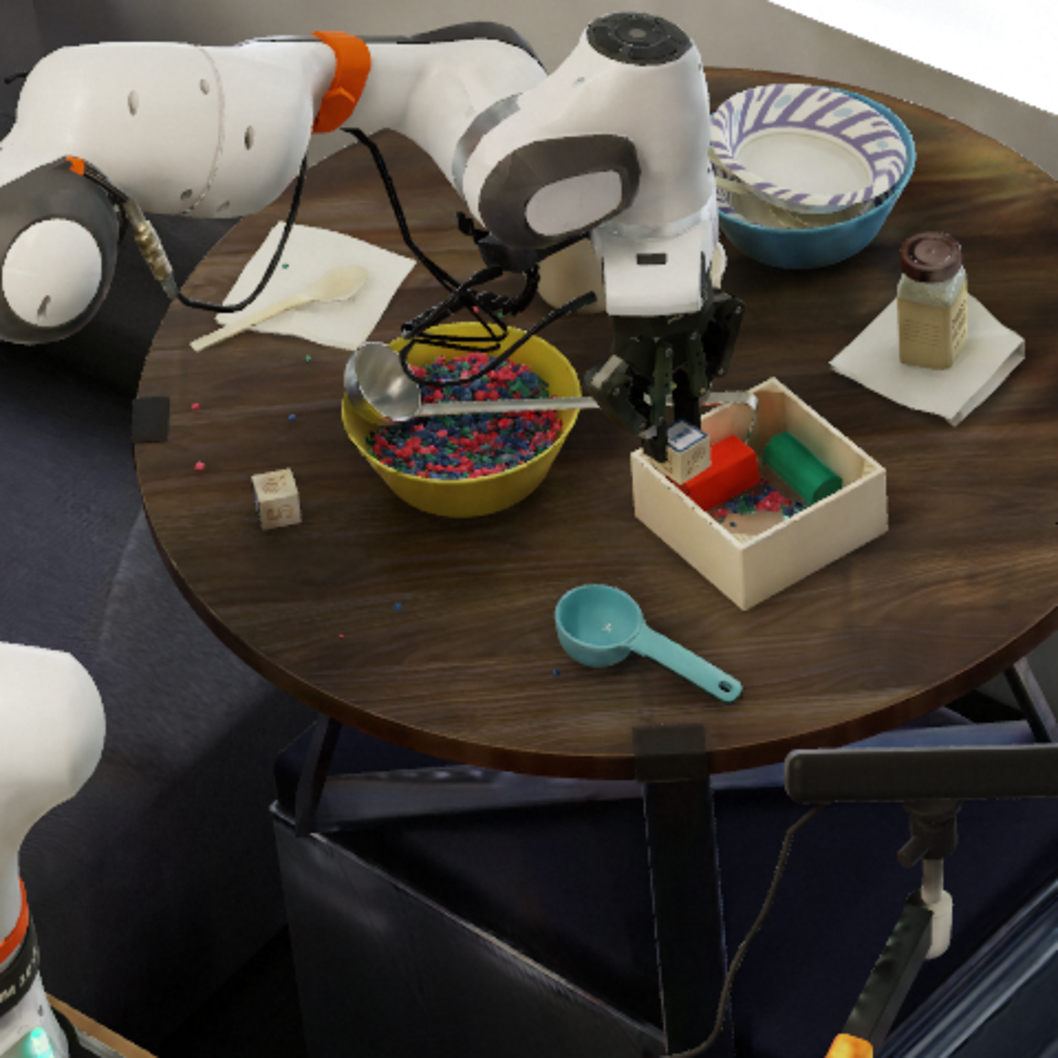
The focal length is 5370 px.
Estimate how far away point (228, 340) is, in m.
4.116
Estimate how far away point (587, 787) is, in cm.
430.9
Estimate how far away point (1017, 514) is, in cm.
389.5
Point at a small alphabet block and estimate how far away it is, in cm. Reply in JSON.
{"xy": [691, 448], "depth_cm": 376.9}
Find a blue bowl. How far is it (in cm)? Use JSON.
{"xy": [829, 250], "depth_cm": 408.0}
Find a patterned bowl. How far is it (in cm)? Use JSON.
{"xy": [752, 137], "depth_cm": 414.6}
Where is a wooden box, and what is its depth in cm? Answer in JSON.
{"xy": [741, 567], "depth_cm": 381.7}
